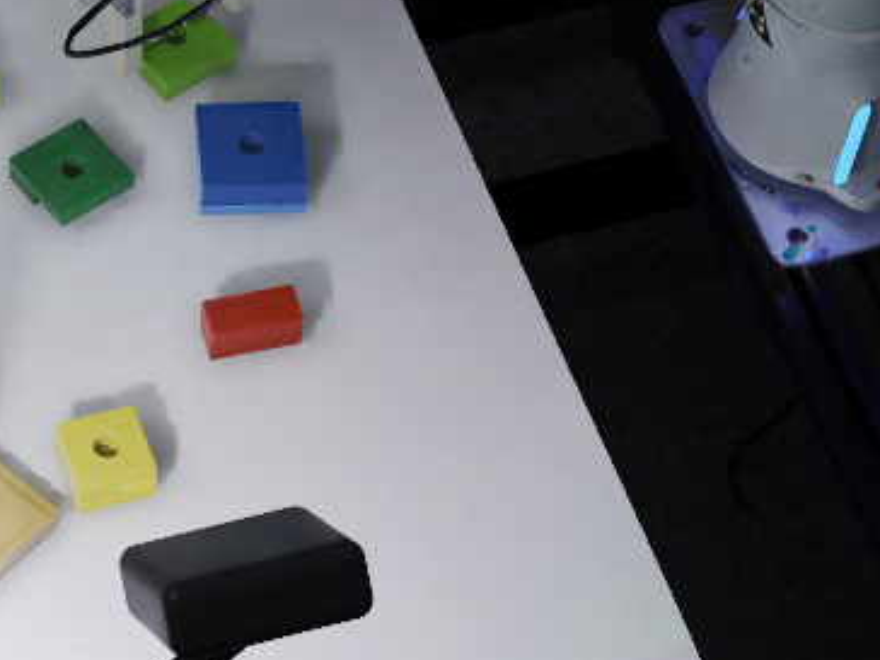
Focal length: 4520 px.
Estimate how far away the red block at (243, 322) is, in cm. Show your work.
Actual span ~ 6.5 cm
Opposite edges: (201, 331), (302, 312)
Span in pixels = sqrt((302 - 201)**2 + (331 - 312)**2) = 103 px
Depth = focal length * actual span / span in pixels = 4520 * 6.5 / 103 = 285.2 cm
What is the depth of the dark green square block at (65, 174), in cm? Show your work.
Actual span ~ 6.4 cm
Opposite edges: (26, 197), (111, 149)
Span in pixels = sqrt((111 - 26)**2 + (197 - 149)**2) = 98 px
Depth = focal length * actual span / span in pixels = 4520 * 6.4 / 98 = 295.2 cm
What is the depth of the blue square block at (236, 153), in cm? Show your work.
Actual span ~ 6.9 cm
Opposite edges: (198, 153), (304, 153)
Span in pixels = 304 - 198 = 106 px
Depth = focal length * actual span / span in pixels = 4520 * 6.9 / 106 = 294.2 cm
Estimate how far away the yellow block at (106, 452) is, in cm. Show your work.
Actual span ~ 5.4 cm
Opposite edges: (65, 466), (147, 439)
Span in pixels = sqrt((147 - 65)**2 + (466 - 439)**2) = 86 px
Depth = focal length * actual span / span in pixels = 4520 * 5.4 / 86 = 283.8 cm
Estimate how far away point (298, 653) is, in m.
2.74
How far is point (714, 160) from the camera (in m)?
3.00
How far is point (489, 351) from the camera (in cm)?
288.8
